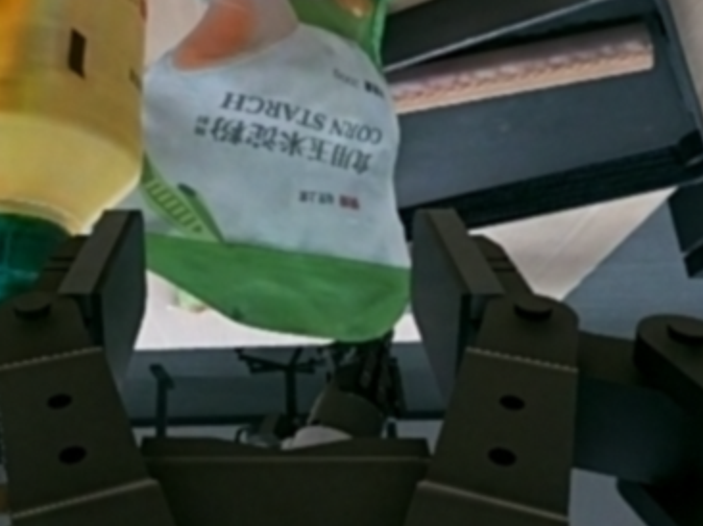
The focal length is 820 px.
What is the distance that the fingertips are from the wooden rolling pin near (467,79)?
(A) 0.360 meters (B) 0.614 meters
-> (A) 0.360 meters
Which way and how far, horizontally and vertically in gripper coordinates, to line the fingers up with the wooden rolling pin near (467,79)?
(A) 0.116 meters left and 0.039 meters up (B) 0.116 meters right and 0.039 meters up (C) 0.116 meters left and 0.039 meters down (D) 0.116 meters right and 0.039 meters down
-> (D) 0.116 meters right and 0.039 meters down
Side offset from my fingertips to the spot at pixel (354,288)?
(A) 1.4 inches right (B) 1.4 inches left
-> (A) 1.4 inches right
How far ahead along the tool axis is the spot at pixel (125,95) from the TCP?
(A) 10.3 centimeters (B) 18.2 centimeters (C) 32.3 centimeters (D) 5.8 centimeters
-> (D) 5.8 centimeters
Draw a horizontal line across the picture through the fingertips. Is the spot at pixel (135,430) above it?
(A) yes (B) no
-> (B) no
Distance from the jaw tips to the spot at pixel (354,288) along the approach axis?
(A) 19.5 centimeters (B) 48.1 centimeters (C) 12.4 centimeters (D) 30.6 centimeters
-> (A) 19.5 centimeters
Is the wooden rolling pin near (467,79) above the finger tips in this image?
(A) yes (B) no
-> (A) yes
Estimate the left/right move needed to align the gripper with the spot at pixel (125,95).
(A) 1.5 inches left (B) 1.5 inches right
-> (A) 1.5 inches left
